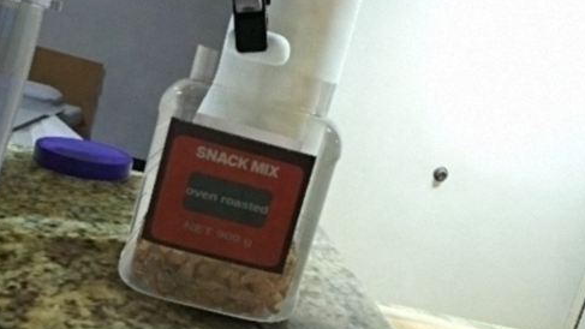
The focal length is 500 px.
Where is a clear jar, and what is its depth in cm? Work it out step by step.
Pixel: (218, 123)
Edge pixels: (204, 309), (267, 61)
Apparent size = sqrt((267 - 204)^2 + (309 - 61)^2) = 256 px
Real size: about 16.6 cm
Distance = focal length * real size / apparent size = 500 * 16.6 / 256 = 32.4 cm
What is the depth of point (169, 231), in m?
0.322
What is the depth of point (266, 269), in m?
0.329
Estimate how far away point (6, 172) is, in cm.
50.4
